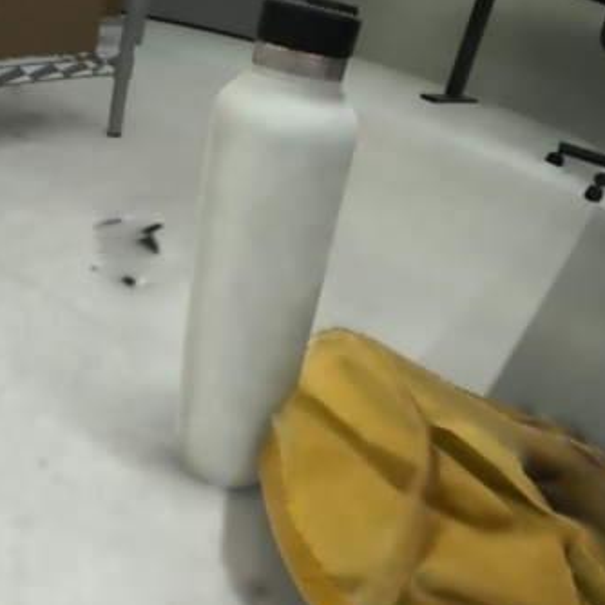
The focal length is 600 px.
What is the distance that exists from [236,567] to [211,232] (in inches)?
7.19

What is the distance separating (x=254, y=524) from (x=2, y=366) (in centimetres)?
23.1

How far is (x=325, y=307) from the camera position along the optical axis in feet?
1.951

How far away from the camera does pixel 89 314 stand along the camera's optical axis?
0.501 meters

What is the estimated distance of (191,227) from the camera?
2.289 feet

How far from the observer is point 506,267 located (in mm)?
812

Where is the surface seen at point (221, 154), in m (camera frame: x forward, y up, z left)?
(0.272, 0.069, 0.038)

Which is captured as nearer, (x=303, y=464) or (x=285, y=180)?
(x=285, y=180)

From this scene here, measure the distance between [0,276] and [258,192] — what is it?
1.216 ft

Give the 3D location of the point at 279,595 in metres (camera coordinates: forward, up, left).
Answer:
(0.300, -0.159, 0.016)

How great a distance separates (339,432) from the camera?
12.81 inches

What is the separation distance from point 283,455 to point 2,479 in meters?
0.182

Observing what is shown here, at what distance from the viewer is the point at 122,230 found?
2.148 ft

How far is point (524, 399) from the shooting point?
52.1cm

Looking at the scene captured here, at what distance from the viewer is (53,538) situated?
30.1cm

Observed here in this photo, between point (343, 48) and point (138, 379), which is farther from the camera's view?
point (138, 379)

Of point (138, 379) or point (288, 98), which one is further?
point (138, 379)
